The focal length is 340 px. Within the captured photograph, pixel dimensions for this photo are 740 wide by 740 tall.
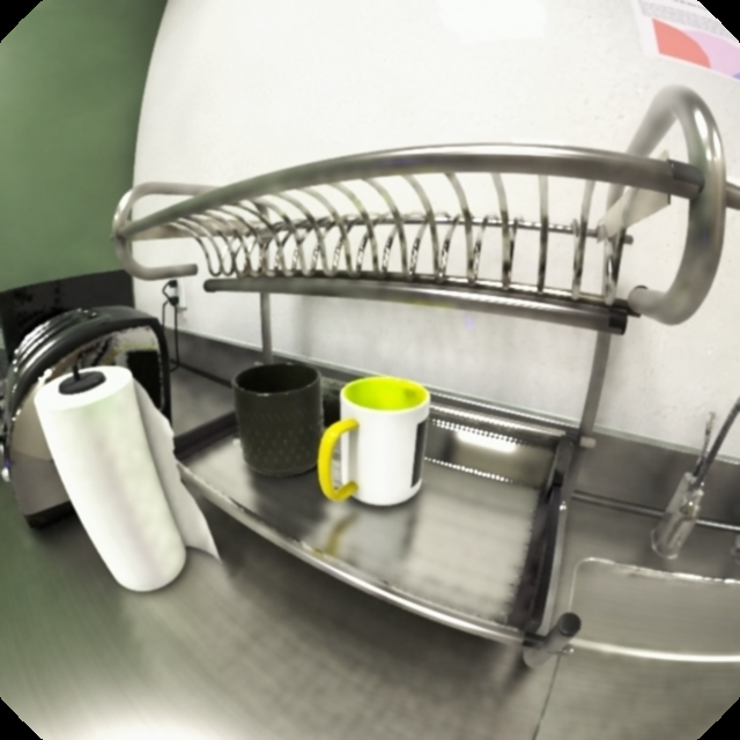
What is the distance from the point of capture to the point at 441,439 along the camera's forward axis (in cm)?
38.2

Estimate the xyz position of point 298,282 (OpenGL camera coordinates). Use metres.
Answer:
(-0.066, 0.081, -0.305)

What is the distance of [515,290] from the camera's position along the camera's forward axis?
22.7 centimetres

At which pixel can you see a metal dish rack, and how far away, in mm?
[505, 528], 277 mm

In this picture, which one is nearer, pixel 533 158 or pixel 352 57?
pixel 533 158

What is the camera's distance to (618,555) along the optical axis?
0.27 meters

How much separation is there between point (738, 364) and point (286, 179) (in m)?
0.50

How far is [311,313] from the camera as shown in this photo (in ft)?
1.85

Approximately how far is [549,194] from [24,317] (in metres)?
0.82

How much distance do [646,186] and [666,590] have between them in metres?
0.42

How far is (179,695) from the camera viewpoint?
0.452 ft

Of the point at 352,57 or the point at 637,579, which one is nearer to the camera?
the point at 637,579

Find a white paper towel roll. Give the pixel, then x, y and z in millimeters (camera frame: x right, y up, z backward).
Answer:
(118, 461), at (-183, -67, -195)

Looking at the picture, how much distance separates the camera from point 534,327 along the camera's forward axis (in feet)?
1.24

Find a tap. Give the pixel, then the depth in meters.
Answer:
(673, 539), 0.237 meters

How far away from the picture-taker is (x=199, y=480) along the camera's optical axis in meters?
0.30

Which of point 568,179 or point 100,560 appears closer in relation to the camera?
point 100,560

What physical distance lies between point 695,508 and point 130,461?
53.5 cm

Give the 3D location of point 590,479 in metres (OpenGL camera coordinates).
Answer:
(0.285, -0.141, -0.361)

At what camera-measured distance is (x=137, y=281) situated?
3.177 feet

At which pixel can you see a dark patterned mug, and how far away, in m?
(282, 434), 0.332 m
